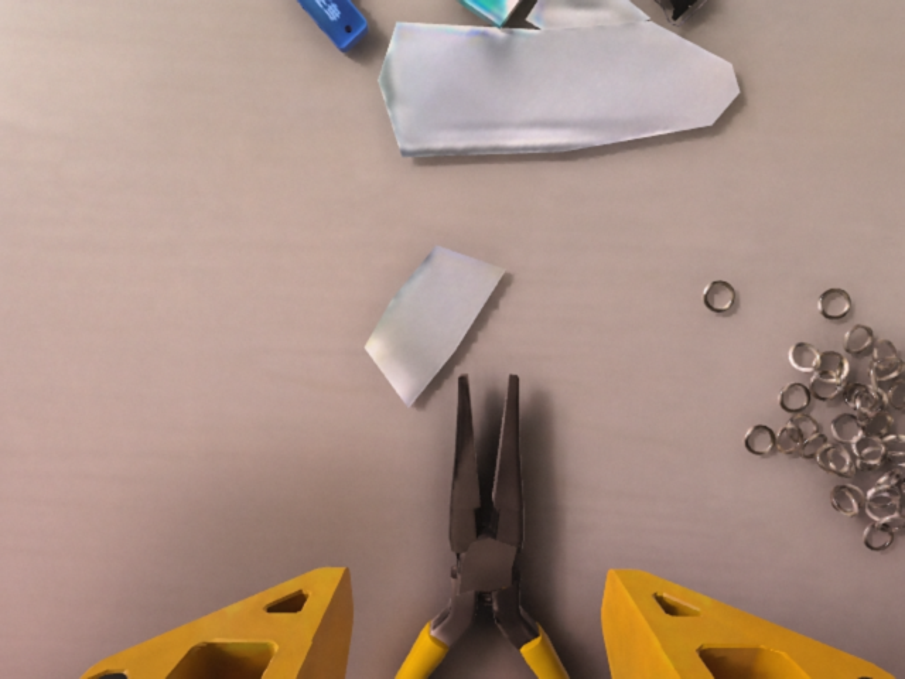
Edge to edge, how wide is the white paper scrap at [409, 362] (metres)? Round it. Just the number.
0.02
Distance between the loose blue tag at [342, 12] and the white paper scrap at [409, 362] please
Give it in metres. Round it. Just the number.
0.08
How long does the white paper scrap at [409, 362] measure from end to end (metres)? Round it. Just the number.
0.04
